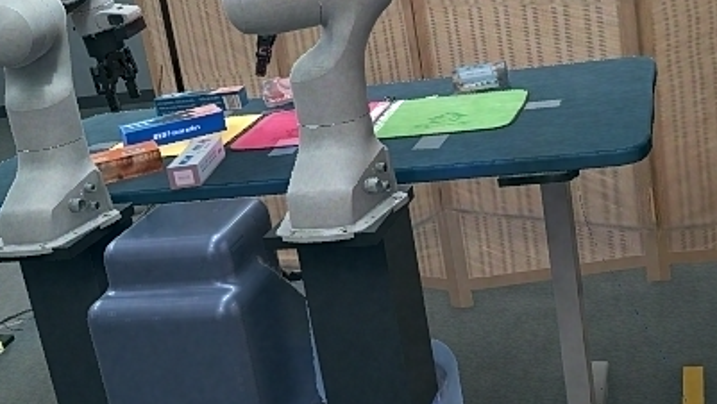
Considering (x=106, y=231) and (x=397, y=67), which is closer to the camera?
(x=106, y=231)

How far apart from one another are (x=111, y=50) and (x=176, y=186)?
0.366 m

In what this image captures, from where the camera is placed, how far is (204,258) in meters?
1.585

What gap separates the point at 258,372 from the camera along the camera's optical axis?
1.607 m

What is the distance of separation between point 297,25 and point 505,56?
140.3 centimetres

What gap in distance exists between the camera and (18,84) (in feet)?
5.797

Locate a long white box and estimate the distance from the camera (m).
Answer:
(186, 167), 1.963 m

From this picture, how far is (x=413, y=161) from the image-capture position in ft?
6.192

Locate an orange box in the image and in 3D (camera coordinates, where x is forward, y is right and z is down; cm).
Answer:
[131,165], at (210.7, -43.5, -7.0)

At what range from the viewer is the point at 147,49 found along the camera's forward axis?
11.213 ft

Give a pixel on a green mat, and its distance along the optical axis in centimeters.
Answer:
[463, 108], 218.5 centimeters

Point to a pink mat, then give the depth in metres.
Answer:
(278, 127), 2.295 metres

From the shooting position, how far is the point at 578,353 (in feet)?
7.328

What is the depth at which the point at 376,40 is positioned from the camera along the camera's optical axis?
2.959 m

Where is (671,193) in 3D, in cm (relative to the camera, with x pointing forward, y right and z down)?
(295.2, 84.7, -2.2)

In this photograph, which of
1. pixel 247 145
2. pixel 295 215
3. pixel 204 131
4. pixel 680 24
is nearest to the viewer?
pixel 295 215

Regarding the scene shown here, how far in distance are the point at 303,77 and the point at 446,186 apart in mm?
1456

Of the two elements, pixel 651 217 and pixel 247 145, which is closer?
pixel 247 145

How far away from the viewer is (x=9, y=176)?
2.298 meters

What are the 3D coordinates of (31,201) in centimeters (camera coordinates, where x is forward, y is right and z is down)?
(172.6, -51.3, -0.2)

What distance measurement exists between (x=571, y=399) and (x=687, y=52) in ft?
3.424
